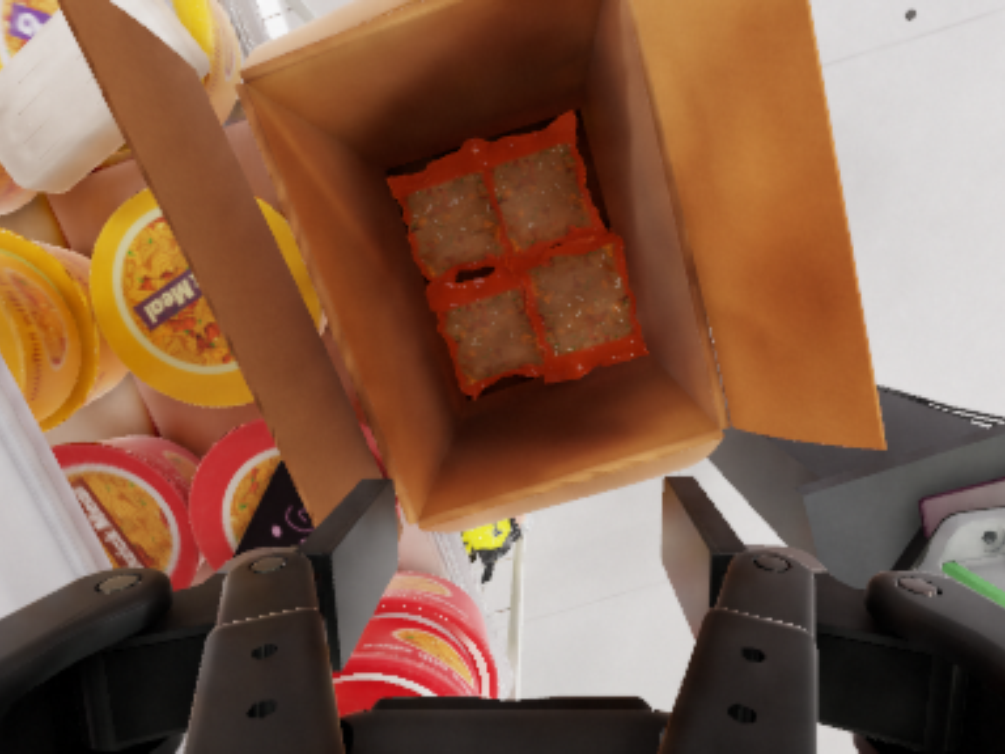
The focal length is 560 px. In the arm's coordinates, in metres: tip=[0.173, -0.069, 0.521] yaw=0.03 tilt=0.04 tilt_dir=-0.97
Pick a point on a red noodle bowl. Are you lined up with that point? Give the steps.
Red noodle bowl: at (234, 485)
Going straight down, the gripper lands at: (530, 317)
Error right in the image ≈ -0.225 m
Error up in the image ≈ -0.103 m
Image right, in the arm's axes = (cos(yaw), sin(yaw)) = (cos(0.03), sin(0.03)) = (1.000, 0.030)
Image up, in the arm's axes = (-sin(yaw), cos(yaw)) = (-0.030, 1.000)
Move = error right · image right + error up · image up = -0.225 · (1.000, 0.030) + (-0.103) · (-0.030, 1.000) = (-0.222, -0.110) m
Target = tip + move = (0.173, -0.069) + (-0.222, -0.110) = (-0.049, -0.179) m
Length of the move = √((-0.222)² + (-0.110)²) = 0.248 m
Lined up (within 0.02 m)? 0.248 ≥ 0.02, so no
